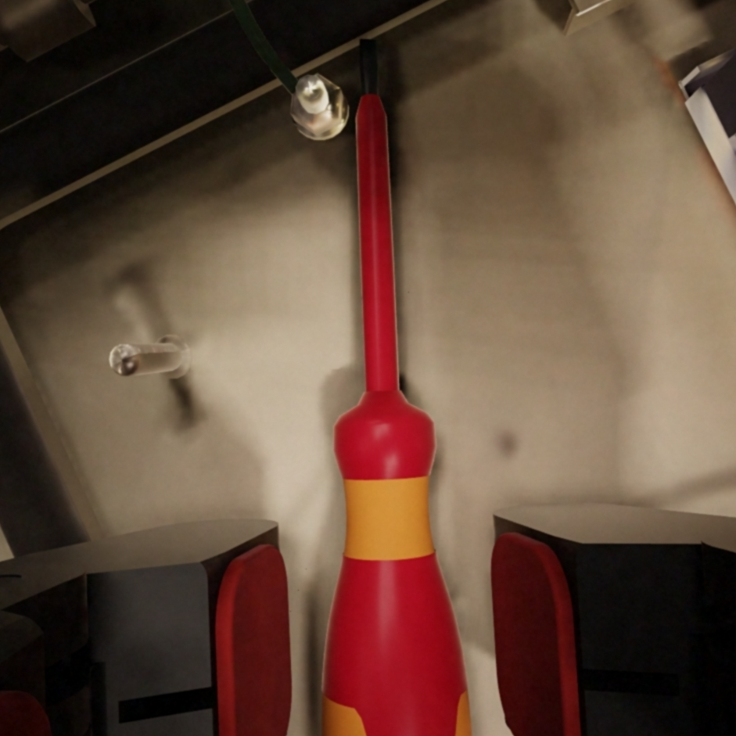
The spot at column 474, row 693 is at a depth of 165 mm.
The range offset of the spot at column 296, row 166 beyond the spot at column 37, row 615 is 79 mm.
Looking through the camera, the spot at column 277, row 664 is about 134 mm away.
